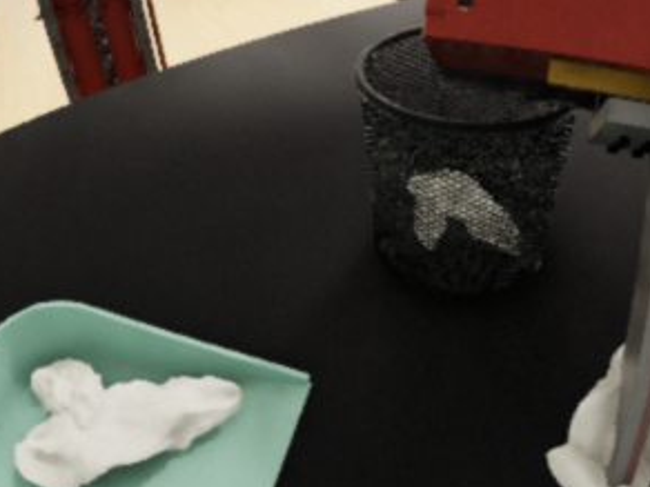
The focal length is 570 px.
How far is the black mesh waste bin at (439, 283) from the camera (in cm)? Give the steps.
Real size ≈ 7.7 cm
Edge pixels: (367, 148), (556, 192)
Size in pixels = √((556 − 367)² + (192 − 148)²) = 194 px
Distance from the camera = focal length × real size ÷ size in pixels = 570 × 7.7 ÷ 194 = 22.6 cm
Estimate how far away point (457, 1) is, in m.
0.135
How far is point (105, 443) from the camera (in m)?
0.177
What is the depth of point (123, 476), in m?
0.180
